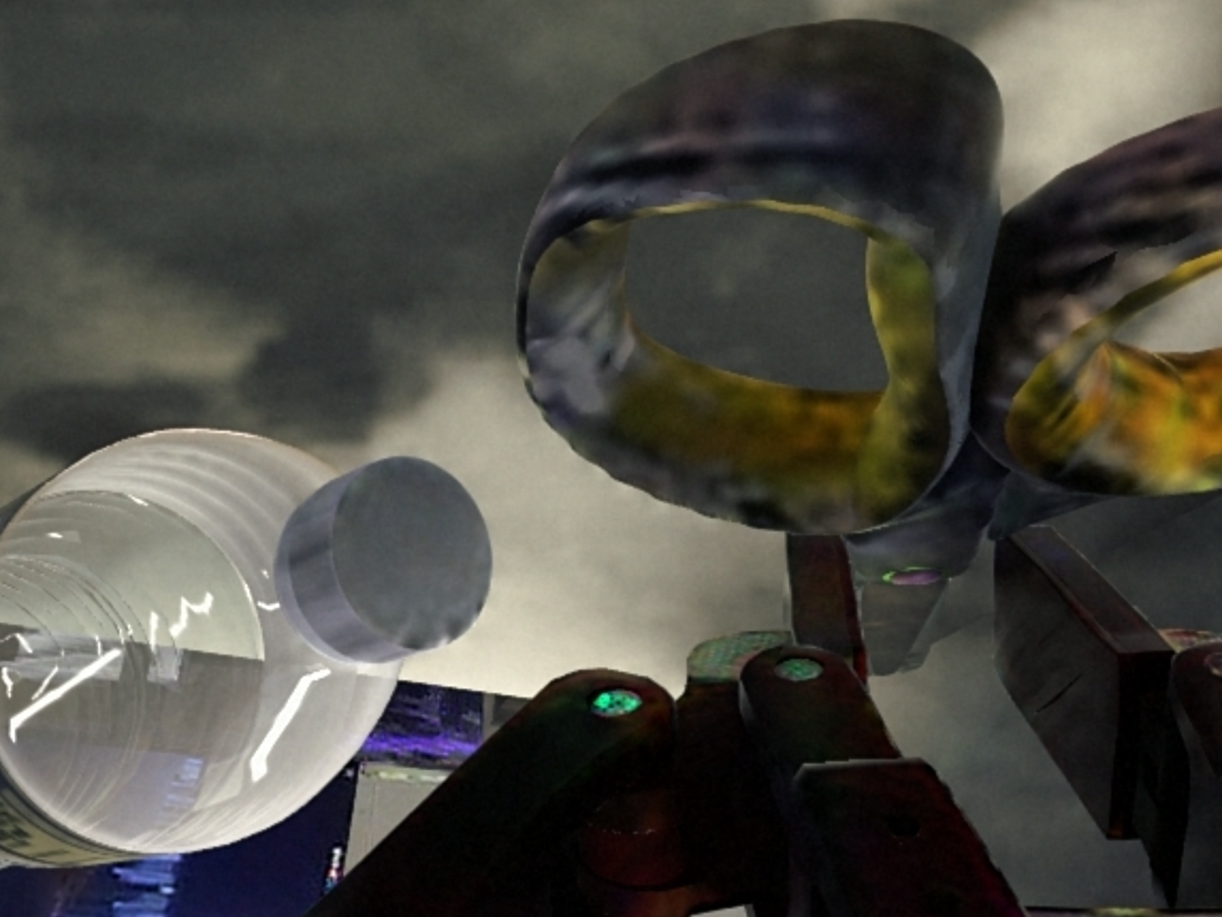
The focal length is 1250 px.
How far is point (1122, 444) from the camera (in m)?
0.122
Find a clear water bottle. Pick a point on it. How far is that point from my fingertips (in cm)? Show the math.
Where the fingertips would meet: pixel (916, 590), depth ~ 16.8 cm
Clear water bottle: pixel (165, 668), depth ~ 16.5 cm
Ahead = object depth - fingertip depth = 16.5 - 16.8 = -0.3 cm
Right of the fingertips ~ -10.0 cm
Down from the fingertips ~ 1.0 cm
Distance = sqrt(ahead**2 + right**2 + down**2) = sqrt((-0.3)**2 + (-10.0)**2 + 1.0**2) = 10.1 cm
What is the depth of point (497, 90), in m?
0.134
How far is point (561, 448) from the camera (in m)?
0.211
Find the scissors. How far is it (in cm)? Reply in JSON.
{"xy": [1218, 192], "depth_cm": 8.6}
